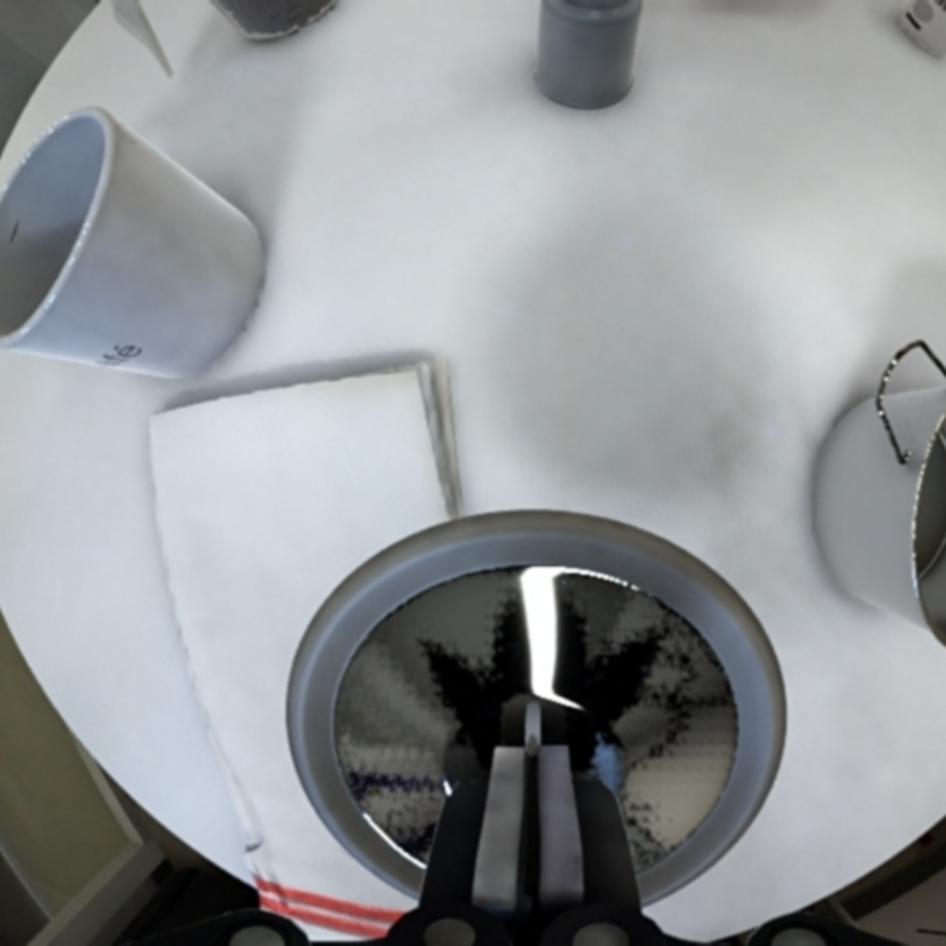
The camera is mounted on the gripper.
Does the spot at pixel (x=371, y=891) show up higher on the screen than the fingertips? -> no
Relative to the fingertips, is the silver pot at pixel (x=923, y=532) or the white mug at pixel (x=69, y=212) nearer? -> silver pot
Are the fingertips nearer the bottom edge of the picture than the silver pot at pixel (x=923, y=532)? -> yes
